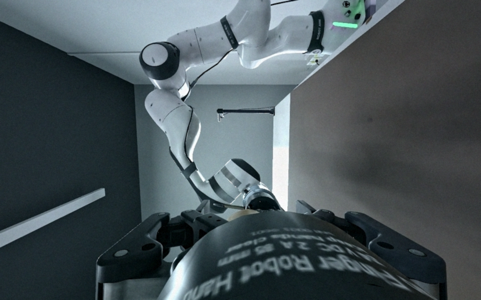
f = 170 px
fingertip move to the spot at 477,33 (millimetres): right by 276, up by 203, forward by 16
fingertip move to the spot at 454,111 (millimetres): right by 276, up by 113, forward by 41
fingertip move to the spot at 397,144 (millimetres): right by 276, up by 74, forward by 126
